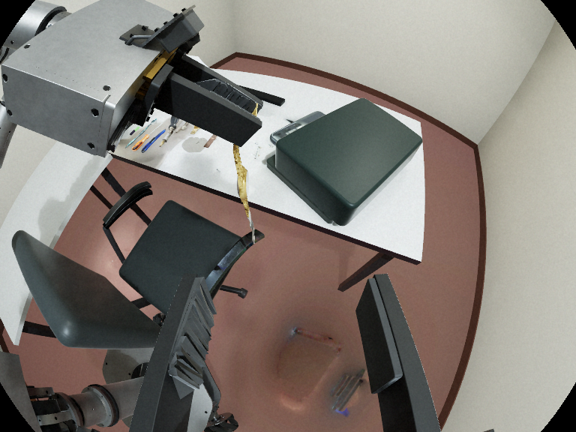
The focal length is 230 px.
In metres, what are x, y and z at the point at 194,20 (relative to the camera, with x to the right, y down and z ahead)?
(-0.057, -0.120, 0.096)

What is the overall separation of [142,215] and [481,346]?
2.210 metres

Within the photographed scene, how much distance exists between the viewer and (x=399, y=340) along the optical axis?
0.217 feet

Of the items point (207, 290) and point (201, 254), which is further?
point (201, 254)

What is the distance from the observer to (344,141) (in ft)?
1.917

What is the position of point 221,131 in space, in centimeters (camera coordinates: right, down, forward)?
(-5.1, -6.5, 16.2)

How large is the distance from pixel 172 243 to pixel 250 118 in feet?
2.829

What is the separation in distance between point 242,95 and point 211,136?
659 millimetres

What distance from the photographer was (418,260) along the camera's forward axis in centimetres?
56.8

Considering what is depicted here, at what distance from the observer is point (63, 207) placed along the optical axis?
0.580 meters

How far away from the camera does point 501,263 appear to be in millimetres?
1099

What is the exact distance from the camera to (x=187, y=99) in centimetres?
13.1

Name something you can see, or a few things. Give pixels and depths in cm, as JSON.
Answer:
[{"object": "large dark box", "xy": [323, 166], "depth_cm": 53.6}, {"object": "gold watch", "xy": [241, 177], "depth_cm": 23.5}]

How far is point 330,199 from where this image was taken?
1.730ft

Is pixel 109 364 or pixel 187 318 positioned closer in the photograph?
pixel 187 318

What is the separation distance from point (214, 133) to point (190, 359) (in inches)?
5.98

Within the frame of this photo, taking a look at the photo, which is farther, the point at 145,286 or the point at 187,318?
the point at 145,286

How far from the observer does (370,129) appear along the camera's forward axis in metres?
0.621
